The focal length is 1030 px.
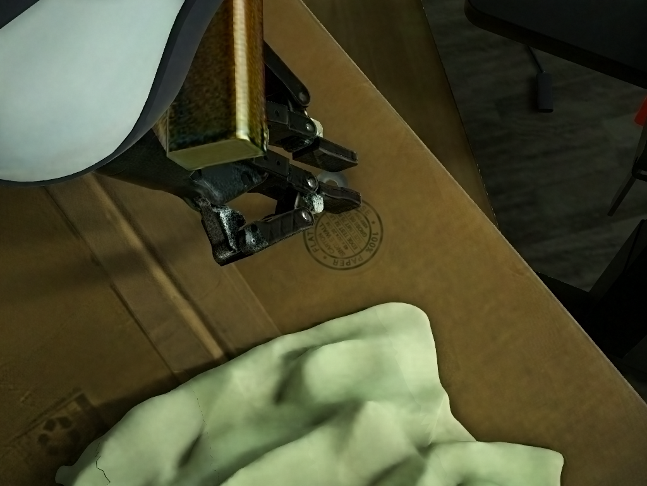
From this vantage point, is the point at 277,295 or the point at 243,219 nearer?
the point at 243,219

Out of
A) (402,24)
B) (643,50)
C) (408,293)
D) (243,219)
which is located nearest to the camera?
(243,219)

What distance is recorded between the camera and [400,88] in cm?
95.4

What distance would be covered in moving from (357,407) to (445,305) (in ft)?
0.33

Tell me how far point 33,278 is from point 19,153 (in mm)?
325

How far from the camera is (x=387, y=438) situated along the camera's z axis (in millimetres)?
552

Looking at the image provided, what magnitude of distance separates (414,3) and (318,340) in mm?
489

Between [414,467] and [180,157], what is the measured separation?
8.54 inches

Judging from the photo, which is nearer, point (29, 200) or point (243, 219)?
point (243, 219)

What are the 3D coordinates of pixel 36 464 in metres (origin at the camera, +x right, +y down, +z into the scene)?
(-0.163, 0.126, 0.587)

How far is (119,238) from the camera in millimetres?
635

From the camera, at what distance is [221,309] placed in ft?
2.03

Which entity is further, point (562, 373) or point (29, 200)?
point (29, 200)

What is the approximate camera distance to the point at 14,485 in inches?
22.94

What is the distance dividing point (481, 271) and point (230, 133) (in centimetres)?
25.3

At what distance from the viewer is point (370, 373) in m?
0.58

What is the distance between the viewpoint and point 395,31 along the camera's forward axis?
0.97 meters

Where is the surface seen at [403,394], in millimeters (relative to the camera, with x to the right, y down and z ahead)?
(44, 84, 571)

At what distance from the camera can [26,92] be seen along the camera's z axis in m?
0.30

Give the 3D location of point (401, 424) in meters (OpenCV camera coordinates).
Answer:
(0.042, 0.099, 0.560)

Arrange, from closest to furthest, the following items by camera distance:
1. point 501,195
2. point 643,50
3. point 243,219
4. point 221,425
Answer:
point 243,219, point 221,425, point 643,50, point 501,195

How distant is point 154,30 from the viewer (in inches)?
12.03
